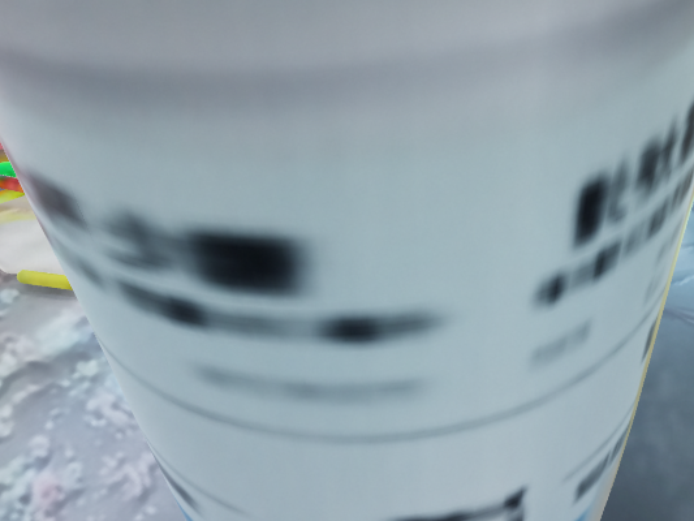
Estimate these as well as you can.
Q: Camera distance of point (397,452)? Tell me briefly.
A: 7.6 centimetres or so.
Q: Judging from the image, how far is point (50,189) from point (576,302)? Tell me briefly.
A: I get 4.8 centimetres.
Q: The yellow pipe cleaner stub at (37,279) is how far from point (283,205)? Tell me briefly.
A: roughly 26.5 centimetres
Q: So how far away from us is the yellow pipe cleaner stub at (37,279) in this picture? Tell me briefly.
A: Its depth is about 29.6 centimetres.
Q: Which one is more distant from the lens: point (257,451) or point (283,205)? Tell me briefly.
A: Probably point (257,451).
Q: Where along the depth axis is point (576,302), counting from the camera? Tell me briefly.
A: Roughly 6.9 centimetres.
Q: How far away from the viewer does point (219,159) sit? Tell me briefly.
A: Depth: 5.6 centimetres.
